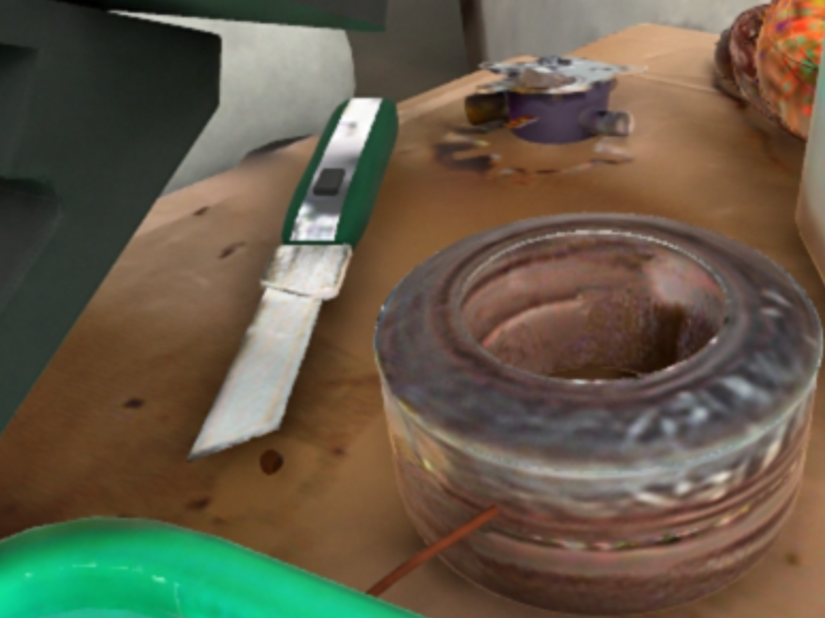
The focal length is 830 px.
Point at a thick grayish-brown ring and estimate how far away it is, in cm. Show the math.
Pixel: (649, 531)
Opposite edges: (385, 415), (811, 415)
Apparent size = 811 - 385 = 426 px
True size ≈ 7.4 cm
Distance = focal length · true size / apparent size = 830 · 7.4 / 426 = 14.4 cm
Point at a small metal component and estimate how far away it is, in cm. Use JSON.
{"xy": [574, 96], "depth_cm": 31.3}
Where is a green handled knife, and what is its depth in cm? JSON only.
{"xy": [263, 391], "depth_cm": 19.4}
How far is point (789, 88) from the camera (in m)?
0.275
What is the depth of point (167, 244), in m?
0.275
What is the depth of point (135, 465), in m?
0.187
